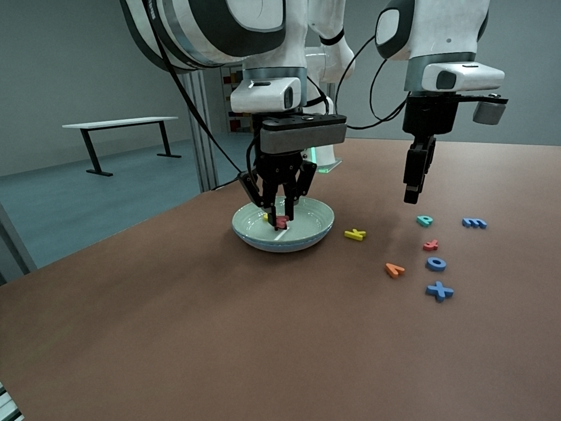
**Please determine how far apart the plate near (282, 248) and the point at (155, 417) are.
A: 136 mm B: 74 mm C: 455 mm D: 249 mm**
D

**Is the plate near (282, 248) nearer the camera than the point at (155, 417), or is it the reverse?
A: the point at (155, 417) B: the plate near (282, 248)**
A

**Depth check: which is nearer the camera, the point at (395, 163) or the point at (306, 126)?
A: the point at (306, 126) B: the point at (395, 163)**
A

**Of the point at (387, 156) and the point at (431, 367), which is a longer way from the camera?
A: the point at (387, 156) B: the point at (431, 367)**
A

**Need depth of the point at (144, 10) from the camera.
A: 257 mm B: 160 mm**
A

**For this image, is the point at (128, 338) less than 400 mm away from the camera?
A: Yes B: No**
A

